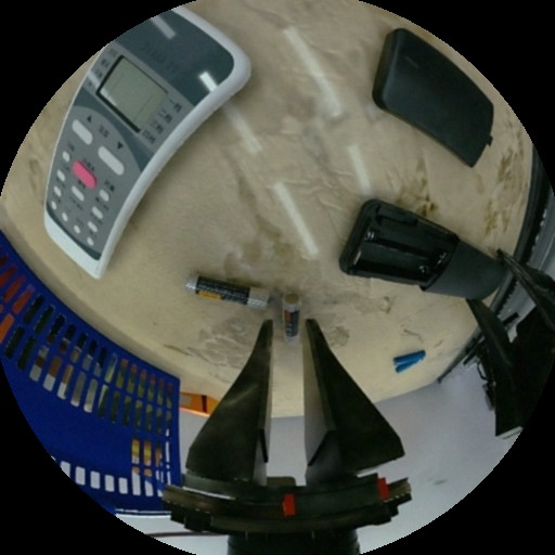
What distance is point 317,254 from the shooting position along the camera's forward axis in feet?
0.300

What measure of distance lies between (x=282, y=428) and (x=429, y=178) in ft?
2.601

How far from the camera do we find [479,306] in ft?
0.314

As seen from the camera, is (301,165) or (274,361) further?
(274,361)

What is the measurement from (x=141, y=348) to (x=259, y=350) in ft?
0.616

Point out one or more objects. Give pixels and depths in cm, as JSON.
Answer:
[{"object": "battery", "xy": [288, 307], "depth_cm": 10.3}, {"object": "blue shopping basket", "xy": [124, 435], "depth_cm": 12.1}, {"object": "black remote control", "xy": [402, 250], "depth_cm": 7.9}, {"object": "white remote control", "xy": [127, 153], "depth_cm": 4.0}]

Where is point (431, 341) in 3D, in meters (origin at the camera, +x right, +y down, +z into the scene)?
(0.181, 0.075, 0.175)

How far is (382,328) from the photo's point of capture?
14.3 cm

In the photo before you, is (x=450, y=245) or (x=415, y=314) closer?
(x=450, y=245)

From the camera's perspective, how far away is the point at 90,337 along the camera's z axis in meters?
0.145

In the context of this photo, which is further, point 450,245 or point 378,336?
point 378,336

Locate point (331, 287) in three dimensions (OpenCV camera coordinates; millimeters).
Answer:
(30, 6, 108)

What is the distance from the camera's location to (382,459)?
0.120 ft

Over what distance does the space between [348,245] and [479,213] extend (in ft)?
0.291

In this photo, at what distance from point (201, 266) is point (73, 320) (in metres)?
0.193

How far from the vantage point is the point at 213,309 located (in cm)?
12.2

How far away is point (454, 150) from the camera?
44 mm

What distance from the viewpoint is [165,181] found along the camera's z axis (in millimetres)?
65
